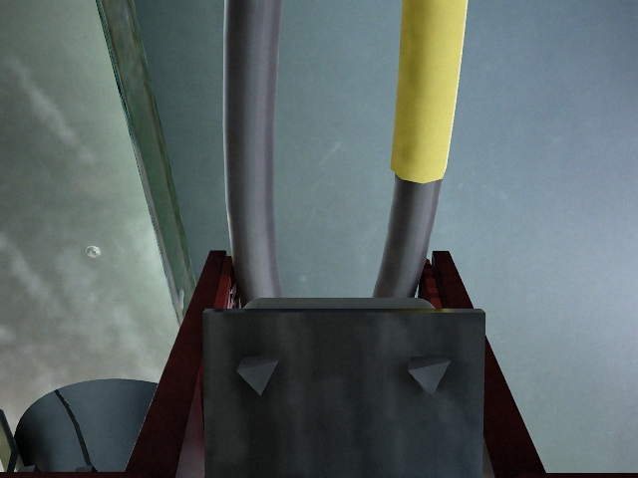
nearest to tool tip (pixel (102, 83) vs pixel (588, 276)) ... pixel (102, 83)
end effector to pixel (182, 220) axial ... 25.9 cm
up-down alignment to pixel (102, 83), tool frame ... down by 1.2 cm
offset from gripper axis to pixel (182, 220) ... left by 8.9 cm / down by 11.6 cm
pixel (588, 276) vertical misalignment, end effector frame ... down by 16.1 cm
